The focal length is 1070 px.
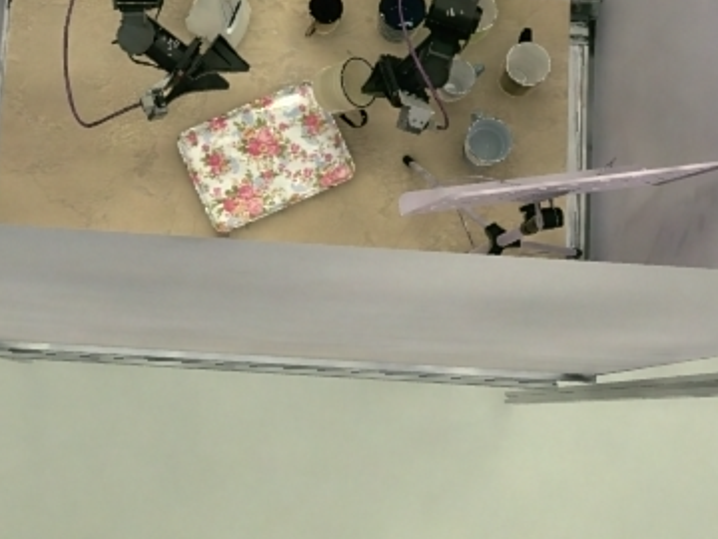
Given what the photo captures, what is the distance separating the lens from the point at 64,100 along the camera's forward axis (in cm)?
204.8

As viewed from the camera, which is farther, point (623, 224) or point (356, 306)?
point (623, 224)

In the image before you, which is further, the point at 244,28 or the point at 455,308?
the point at 244,28

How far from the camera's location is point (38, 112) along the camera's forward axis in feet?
6.693

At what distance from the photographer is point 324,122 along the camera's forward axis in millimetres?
2086

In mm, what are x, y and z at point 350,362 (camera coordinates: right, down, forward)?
(-18, 176, 2042)

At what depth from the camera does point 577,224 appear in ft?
7.003

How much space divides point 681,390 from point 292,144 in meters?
0.863

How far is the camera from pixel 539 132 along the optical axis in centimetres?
212.7

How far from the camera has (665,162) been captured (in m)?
1.809

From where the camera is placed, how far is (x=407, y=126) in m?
1.837

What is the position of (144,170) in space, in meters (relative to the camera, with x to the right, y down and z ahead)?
(-0.413, -0.190, 2.043)

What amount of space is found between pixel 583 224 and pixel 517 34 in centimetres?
39.7

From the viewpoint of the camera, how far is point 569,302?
1071mm

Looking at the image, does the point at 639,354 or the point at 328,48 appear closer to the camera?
the point at 639,354

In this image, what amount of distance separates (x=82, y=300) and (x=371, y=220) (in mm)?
895

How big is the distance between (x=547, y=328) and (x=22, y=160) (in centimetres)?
116.0

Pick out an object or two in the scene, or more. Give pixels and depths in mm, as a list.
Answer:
- black-handled mug (527, 62): 2108 mm
- cream mug (338, 90): 1907 mm
- tripod (409, 206): 1625 mm
- patterned tray (262, 142): 2067 mm
